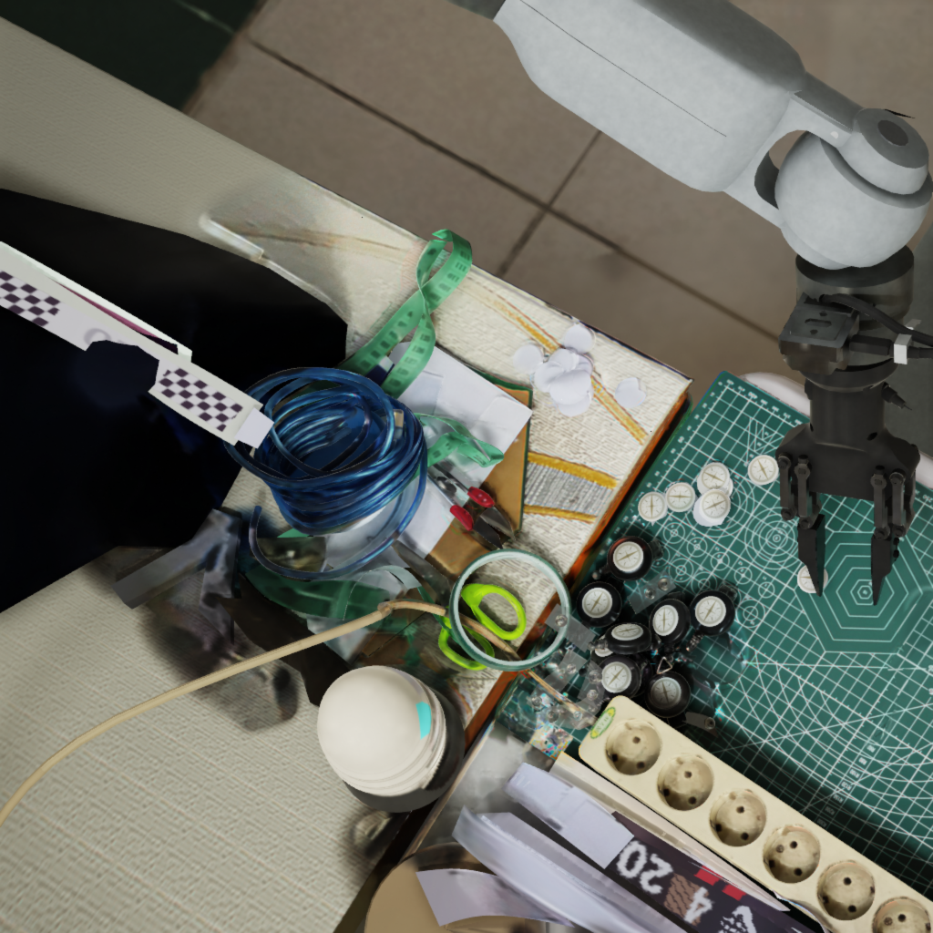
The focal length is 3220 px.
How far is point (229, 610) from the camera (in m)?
2.330
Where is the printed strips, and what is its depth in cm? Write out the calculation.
Position in the image: (590, 800)
Edges: (639, 888), (679, 829)
Span in pixels = sqrt((679 - 639)**2 + (888 - 829)**2) = 71 px
True span ~ 5.0 cm
Depth = focal length * true span / span in pixels = 3220 * 5.0 / 71 = 226.8 cm
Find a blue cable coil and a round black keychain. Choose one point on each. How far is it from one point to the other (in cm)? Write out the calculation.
Blue cable coil: pixel (313, 482), depth ~ 229.4 cm
Round black keychain: pixel (710, 620), depth ~ 224.6 cm
Gap in the image plane ~ 29.5 cm
Depth gap = 229.4 - 224.6 = 4.8 cm
Total distance = sqrt(gap in the image plane**2 + depth gap**2) = sqrt(29.5**2 + 4.8**2) = 29.9 cm
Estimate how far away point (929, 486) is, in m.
2.251
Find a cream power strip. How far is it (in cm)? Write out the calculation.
Position in the image: (755, 837)
Edges: (737, 867), (781, 801)
Span in pixels = sqrt((781 - 737)**2 + (867 - 801)**2) = 79 px
True span ~ 5.4 cm
Depth = focal length * true span / span in pixels = 3220 * 5.4 / 79 = 220.1 cm
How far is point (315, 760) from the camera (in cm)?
228.9
